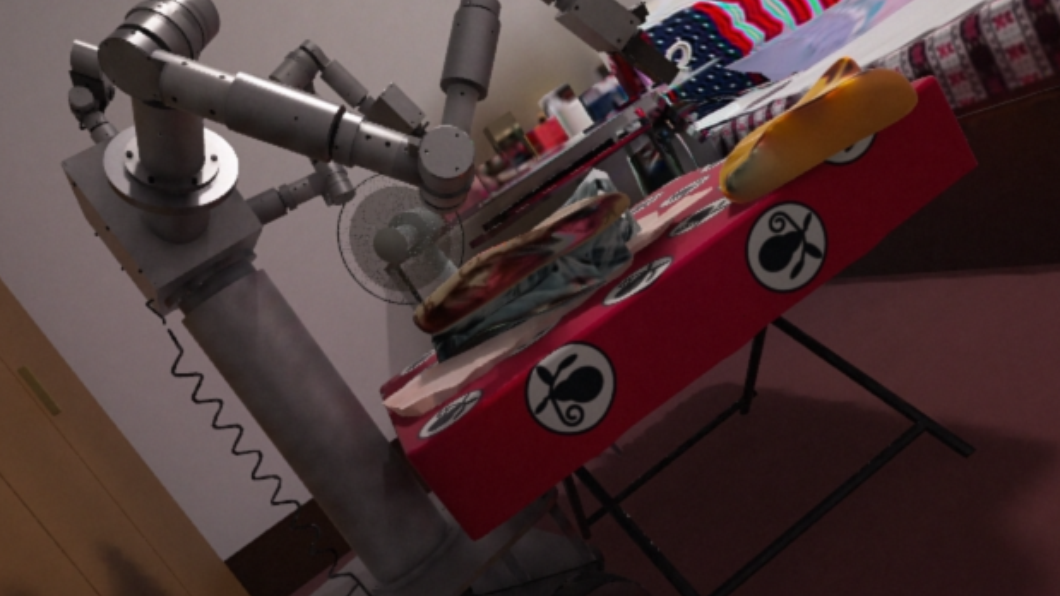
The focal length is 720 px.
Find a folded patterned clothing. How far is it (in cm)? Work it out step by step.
Location: (588, 221)
Opposite edges: (414, 321), (621, 193)
Apparent span = √((621 − 414)² + (321 − 193)²) = 243 px
True span ≈ 35.0 cm
Distance = focal length × true span ÷ apparent span = 720 × 35.0 ÷ 243 = 103.7 cm
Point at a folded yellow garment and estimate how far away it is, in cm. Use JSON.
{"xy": [773, 148], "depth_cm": 89.4}
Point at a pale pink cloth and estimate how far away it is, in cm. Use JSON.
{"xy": [506, 343], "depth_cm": 100.6}
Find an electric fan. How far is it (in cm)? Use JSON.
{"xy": [379, 247], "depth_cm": 180.3}
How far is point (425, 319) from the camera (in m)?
1.06
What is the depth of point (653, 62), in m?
0.98
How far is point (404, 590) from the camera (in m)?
1.16
